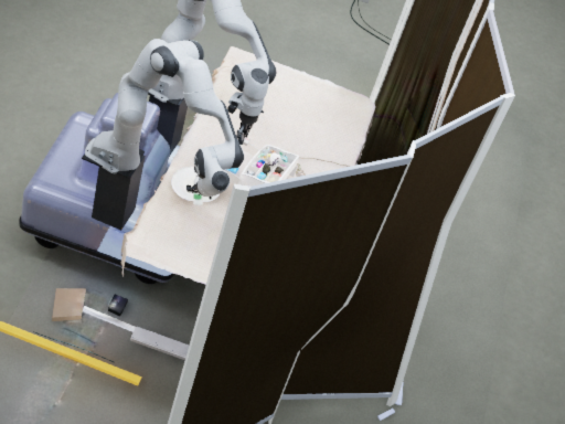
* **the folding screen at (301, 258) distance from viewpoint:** 364 cm
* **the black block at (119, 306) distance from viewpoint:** 500 cm
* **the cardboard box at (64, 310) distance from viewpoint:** 491 cm
